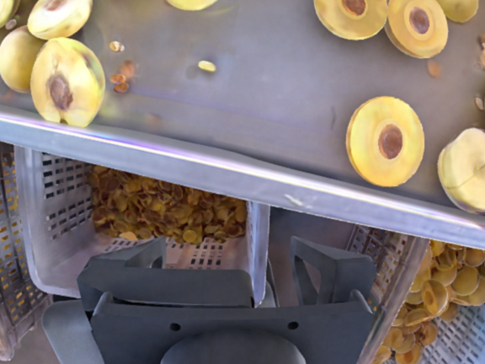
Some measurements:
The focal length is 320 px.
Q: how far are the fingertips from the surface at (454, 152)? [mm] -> 210 millimeters
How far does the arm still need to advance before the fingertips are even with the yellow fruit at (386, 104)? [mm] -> 51 millimeters
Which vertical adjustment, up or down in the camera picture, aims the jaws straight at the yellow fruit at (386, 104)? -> up
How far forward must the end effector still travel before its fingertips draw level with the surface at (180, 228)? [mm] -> 391 millimeters
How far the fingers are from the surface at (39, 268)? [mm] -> 378 millimeters
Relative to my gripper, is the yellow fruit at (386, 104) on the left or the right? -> right
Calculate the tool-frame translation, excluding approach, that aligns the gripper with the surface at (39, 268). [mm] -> left: 286 millimeters; down: 166 millimeters
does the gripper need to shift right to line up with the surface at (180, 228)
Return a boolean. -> false
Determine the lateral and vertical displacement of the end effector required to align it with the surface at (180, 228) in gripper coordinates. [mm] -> left: 86 millimeters; down: 198 millimeters
